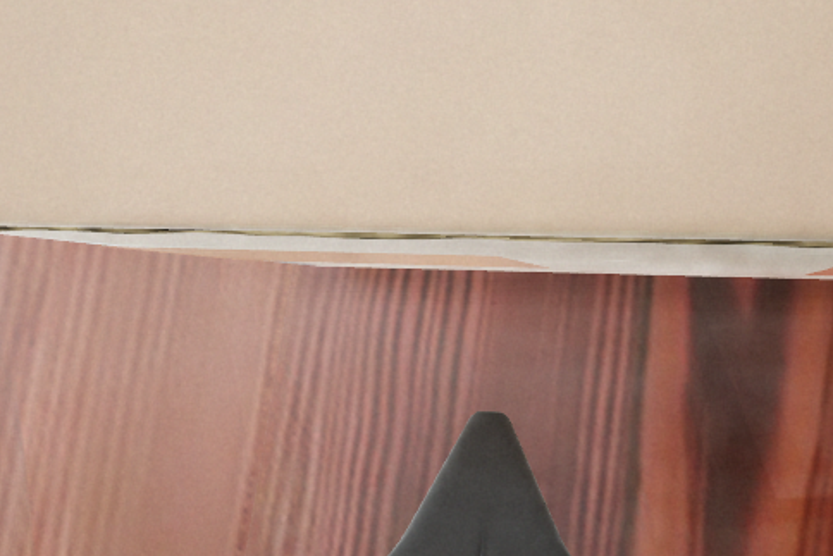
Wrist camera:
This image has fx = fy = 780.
**Operator check: pixel (795,531) left or right of TCP?**
Pixel (795,531) is positioned to the gripper's right.

**Operator check: pixel (811,458) left or right of TCP?**
Pixel (811,458) is positioned to the gripper's right.

**Moving forward 8.9 cm along where it's aimed, does the hand stay short of pixel (811,458)?**
No.

